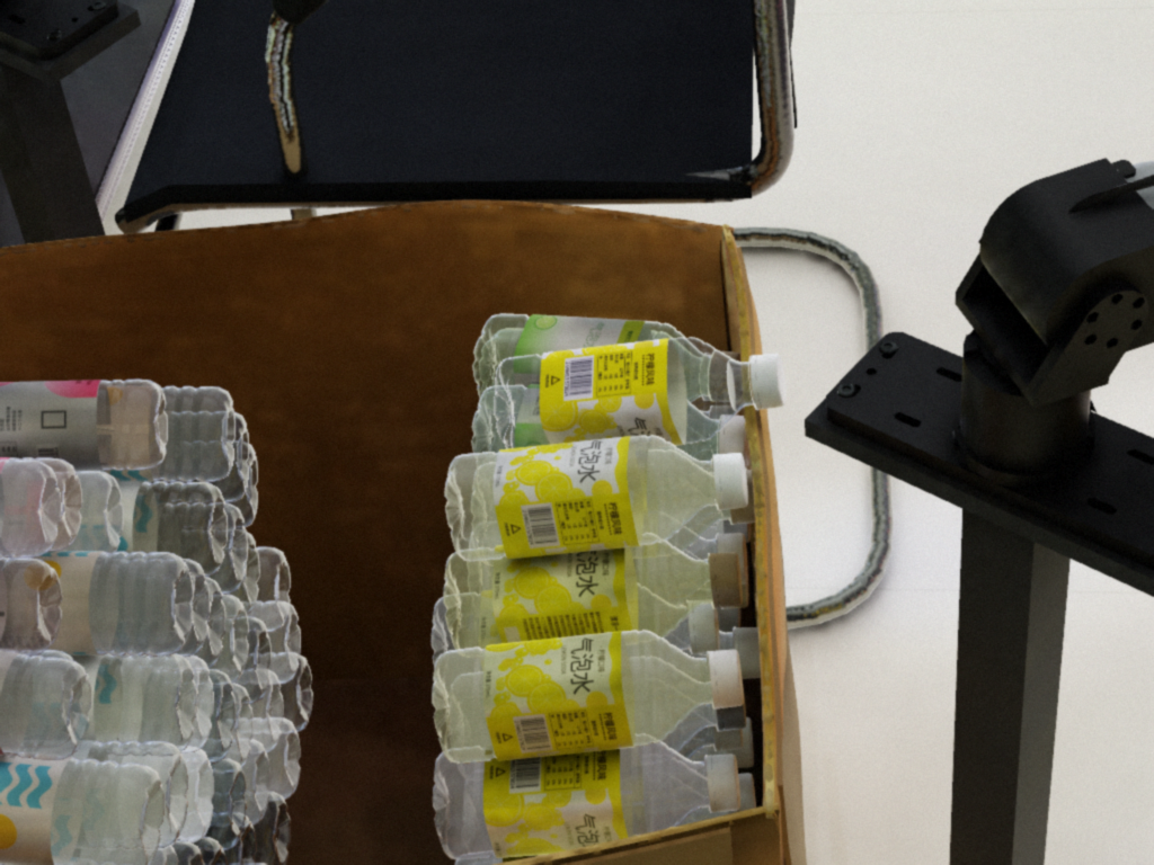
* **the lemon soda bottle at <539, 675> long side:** 0.15 metres.
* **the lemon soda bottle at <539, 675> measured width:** 0.06 metres.
